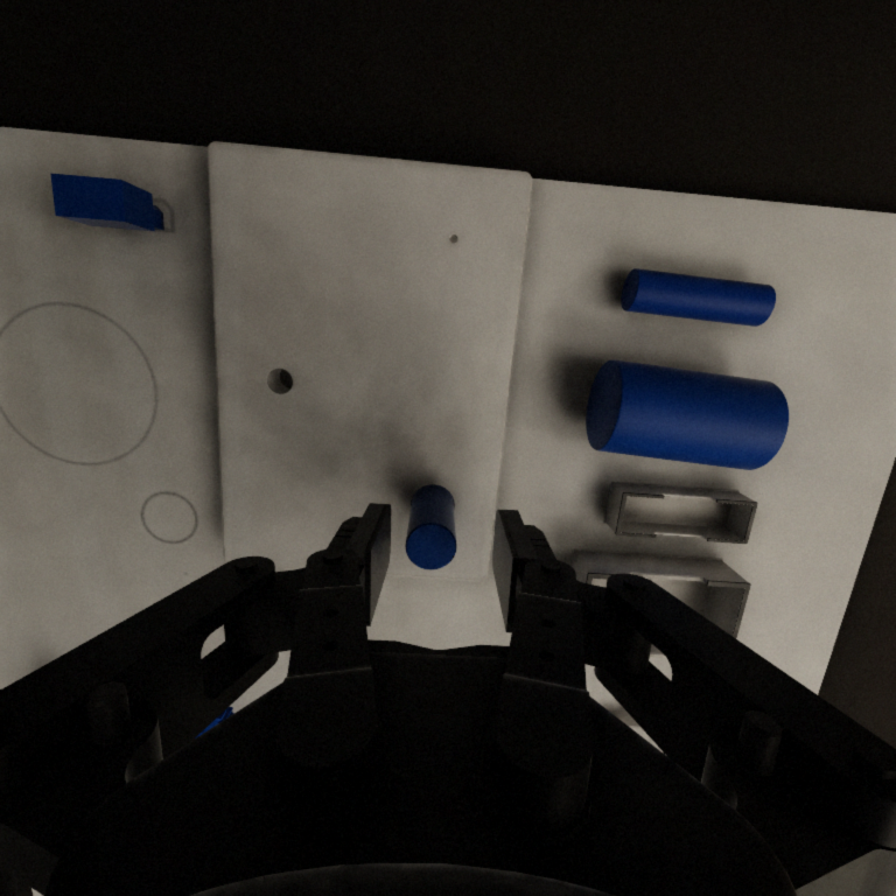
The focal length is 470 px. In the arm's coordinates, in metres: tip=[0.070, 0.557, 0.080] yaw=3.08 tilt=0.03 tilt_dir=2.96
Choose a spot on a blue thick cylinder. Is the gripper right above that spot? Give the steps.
Blue thick cylinder: pixel (714, 415)
Going straight down, the gripper lands at: (441, 494)
Error right in the picture ≈ 0.088 m
Error up in the picture ≈ 0.044 m
Picture right, in the arm's axes = (cos(yaw), sin(yaw)) = (cos(3.08), sin(3.08)) = (-0.998, 0.062)
Picture up, in the arm's axes = (-sin(yaw), cos(yaw)) = (-0.062, -0.998)
Move = error right * picture right + error up * picture up = 0.088 * (-0.998, 0.062) + 0.044 * (-0.062, -0.998) = (-0.091, -0.038) m
New position = tip + move = (0.070, 0.557) + (-0.091, -0.038) = (-0.021, 0.519) m
Distance to move = sqrt((-0.091)^2 + (-0.038)^2) = 0.099 m
Lined up (within 0.02 m)? 0.099 >= 0.02, so no
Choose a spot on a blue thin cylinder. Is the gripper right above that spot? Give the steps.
Blue thin cylinder: pixel (726, 300)
Going straight down, the gripper lands at: (441, 494)
Error right in the picture ≈ 0.096 m
Error up in the picture ≈ 0.081 m
Picture right, in the arm's axes = (cos(yaw), sin(yaw)) = (cos(3.08), sin(3.08)) = (-0.998, 0.062)
Picture up, in the arm's axes = (-sin(yaw), cos(yaw)) = (-0.062, -0.998)
Move = error right * picture right + error up * picture up = 0.096 * (-0.998, 0.062) + 0.081 * (-0.062, -0.998) = (-0.101, -0.075) m
New position = tip + move = (0.070, 0.557) + (-0.101, -0.075) = (-0.031, 0.482) m
Distance to move = sqrt((-0.101)^2 + (-0.075)^2) = 0.126 m
Lined up (within 0.02 m)? 0.126 >= 0.02, so no
